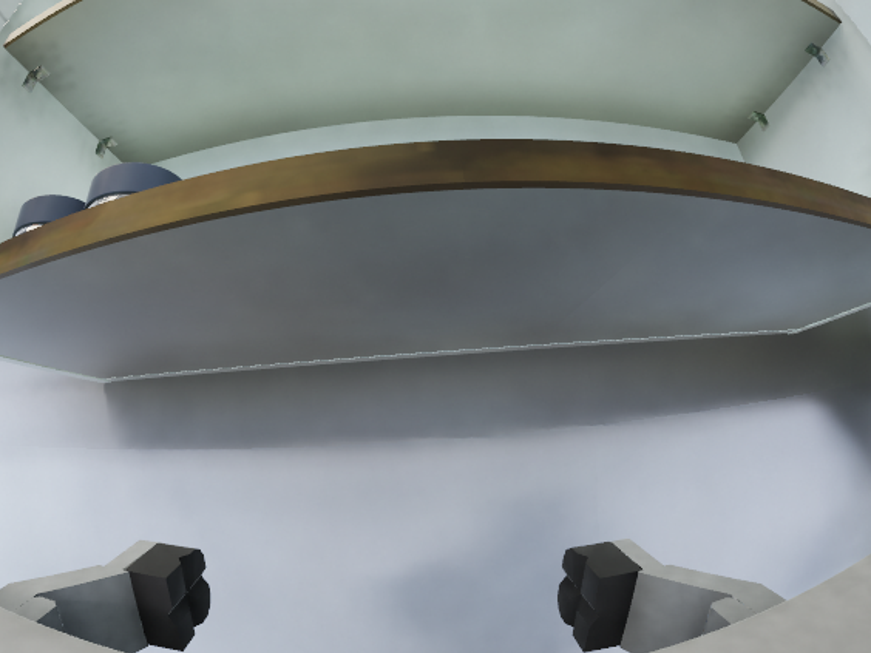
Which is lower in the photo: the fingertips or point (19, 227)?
In the photo, the fingertips appear lower than point (19, 227).
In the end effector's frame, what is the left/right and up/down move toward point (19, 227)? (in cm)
Move 30.6 centimeters to the left and 15.7 centimeters up.
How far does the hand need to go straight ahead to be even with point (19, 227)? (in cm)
17.4 centimeters or so.
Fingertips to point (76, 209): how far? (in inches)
Something like 14.6 inches.
